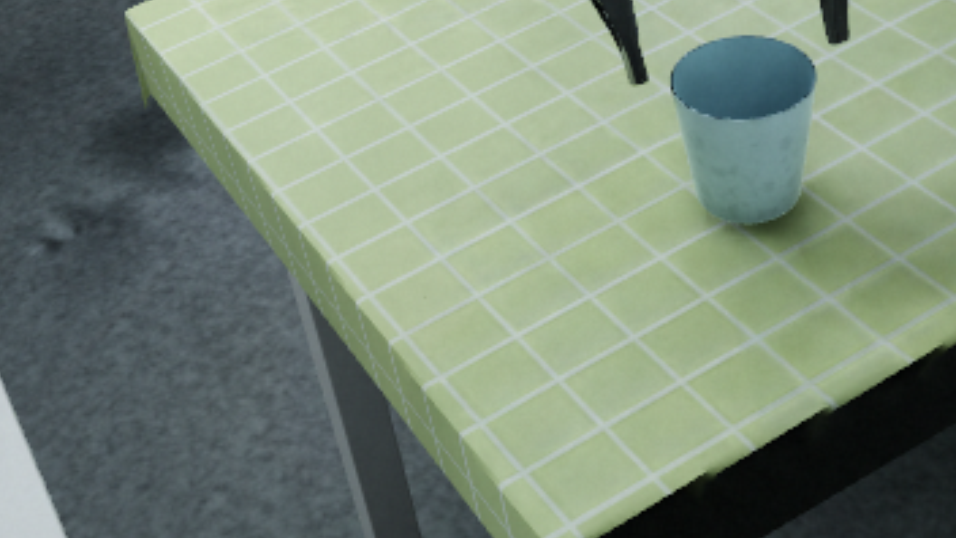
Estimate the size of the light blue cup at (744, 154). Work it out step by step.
Real size ≈ 10.2 cm
Edges: (744, 36), (744, 222)
Apparent size = 222 − 36 = 186 px
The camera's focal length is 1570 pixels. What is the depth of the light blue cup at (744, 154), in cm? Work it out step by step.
Distance from the camera = focal length × real size ÷ apparent size = 1570 × 10.2 ÷ 186 = 86.1 cm
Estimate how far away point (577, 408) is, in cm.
78.3
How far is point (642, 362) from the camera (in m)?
0.80
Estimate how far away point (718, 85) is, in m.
0.88
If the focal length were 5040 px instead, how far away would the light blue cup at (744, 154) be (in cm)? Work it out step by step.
Distance from the camera = focal length × real size ÷ apparent size = 5040 × 10.2 ÷ 186 = 276.4 cm
